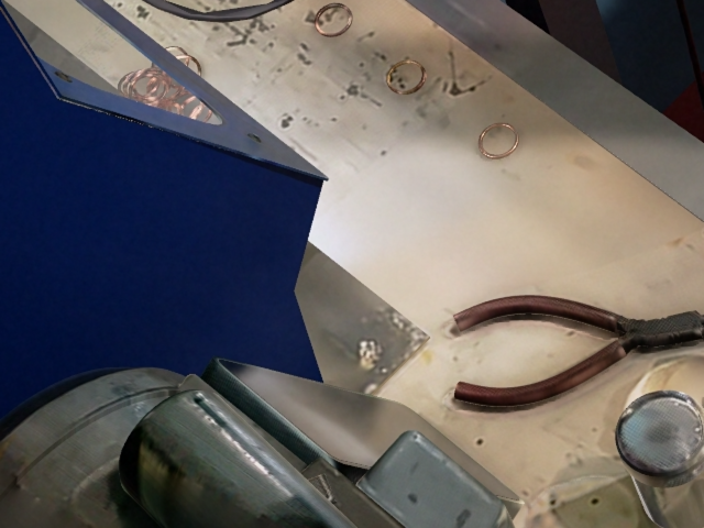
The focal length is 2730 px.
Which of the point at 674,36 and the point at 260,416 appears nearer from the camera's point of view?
the point at 260,416

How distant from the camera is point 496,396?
1278mm

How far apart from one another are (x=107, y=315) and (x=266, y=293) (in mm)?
101

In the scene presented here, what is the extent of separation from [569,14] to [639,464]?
27.14 inches

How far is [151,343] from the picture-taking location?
1194mm

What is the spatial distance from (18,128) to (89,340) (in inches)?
5.53

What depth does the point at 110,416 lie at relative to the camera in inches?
43.50

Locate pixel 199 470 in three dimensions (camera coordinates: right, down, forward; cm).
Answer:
(-5.7, 7.8, 102.8)

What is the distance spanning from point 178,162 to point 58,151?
7.3 centimetres

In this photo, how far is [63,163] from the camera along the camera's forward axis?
1.081 m

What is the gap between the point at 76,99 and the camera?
1.067 m

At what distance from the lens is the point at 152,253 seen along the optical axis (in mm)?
1157

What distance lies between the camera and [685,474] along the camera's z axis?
117.9 centimetres

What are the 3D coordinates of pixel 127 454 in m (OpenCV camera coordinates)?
(-0.086, 0.073, 1.047)

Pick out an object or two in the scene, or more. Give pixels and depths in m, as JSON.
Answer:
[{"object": "red handled pliers", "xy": [683, 323], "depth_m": 1.272}]

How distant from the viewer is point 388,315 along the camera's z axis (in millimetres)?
1323

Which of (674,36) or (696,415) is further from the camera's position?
(674,36)

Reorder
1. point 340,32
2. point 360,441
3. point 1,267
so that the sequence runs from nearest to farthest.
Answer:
point 1,267 < point 360,441 < point 340,32
